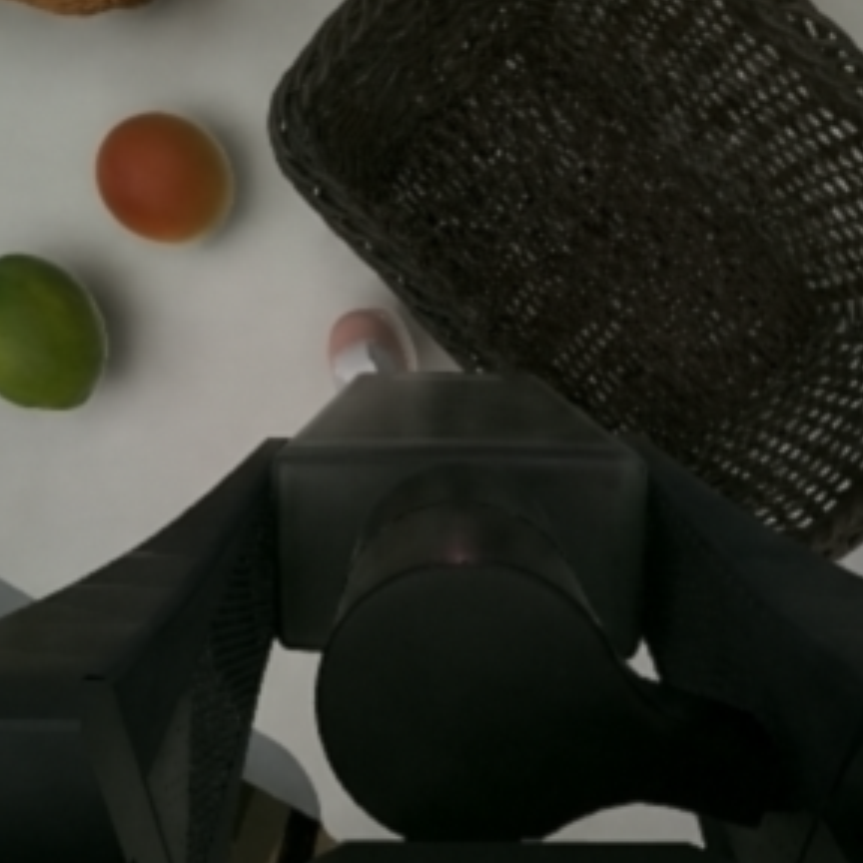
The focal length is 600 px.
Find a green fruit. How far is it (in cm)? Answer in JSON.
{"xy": [58, 364], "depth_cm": 29.8}
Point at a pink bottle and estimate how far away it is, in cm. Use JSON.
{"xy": [343, 331], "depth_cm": 25.4}
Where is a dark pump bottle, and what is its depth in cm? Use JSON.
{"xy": [471, 540], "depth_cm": 6.4}
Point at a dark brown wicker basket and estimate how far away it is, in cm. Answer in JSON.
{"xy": [361, 70], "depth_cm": 26.4}
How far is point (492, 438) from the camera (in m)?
0.10
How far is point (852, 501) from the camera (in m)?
0.25
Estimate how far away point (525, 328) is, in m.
0.32
